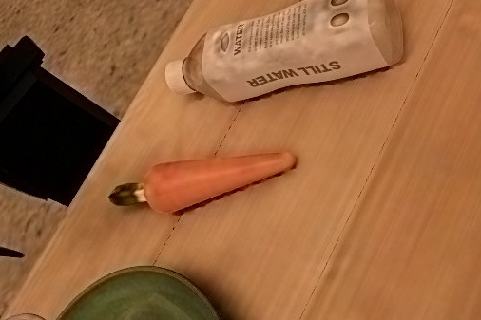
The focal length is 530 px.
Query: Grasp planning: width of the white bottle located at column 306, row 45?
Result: 63 mm
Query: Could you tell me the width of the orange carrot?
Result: 34 mm
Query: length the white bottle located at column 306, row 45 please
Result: 189 mm
